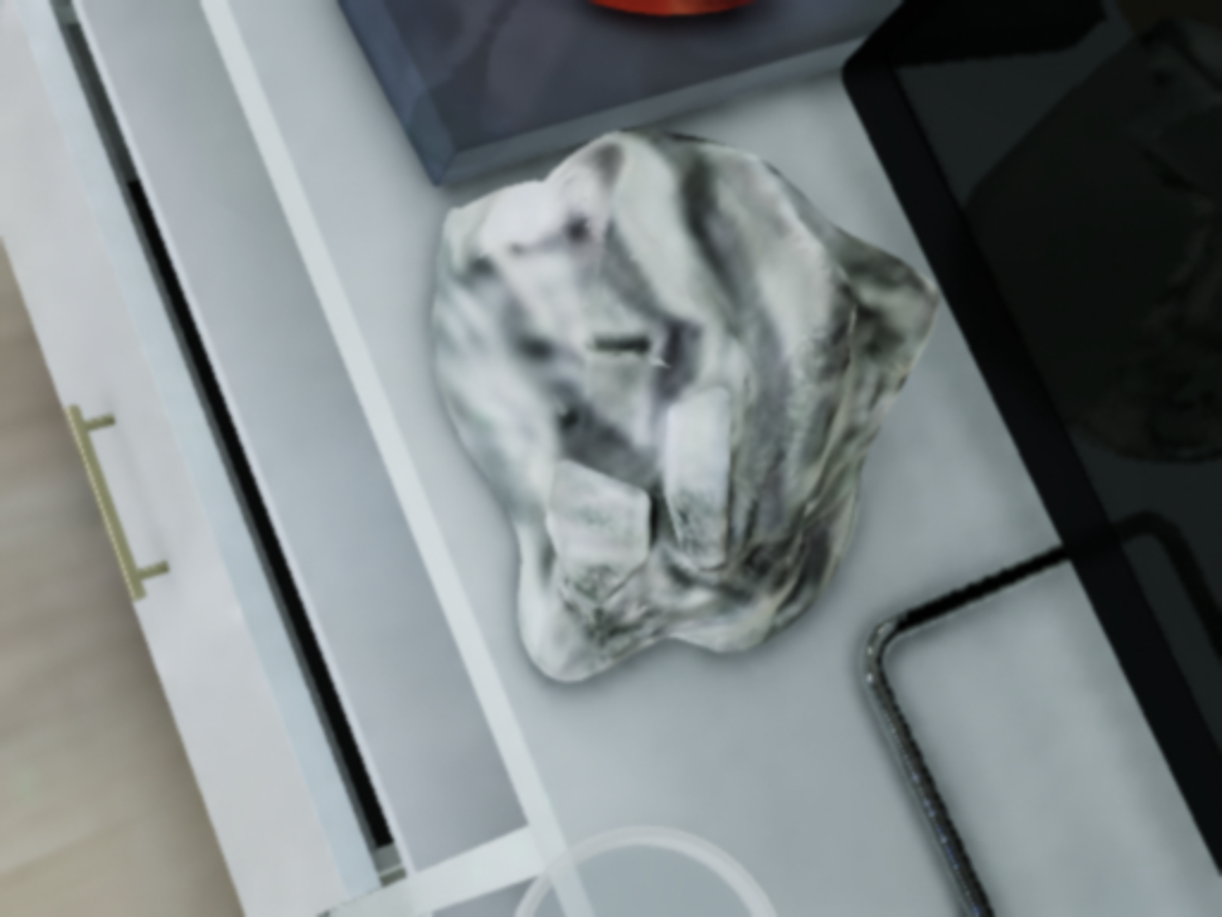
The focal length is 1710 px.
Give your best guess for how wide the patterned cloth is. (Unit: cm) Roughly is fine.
19 centimetres.

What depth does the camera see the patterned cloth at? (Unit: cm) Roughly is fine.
64 centimetres.

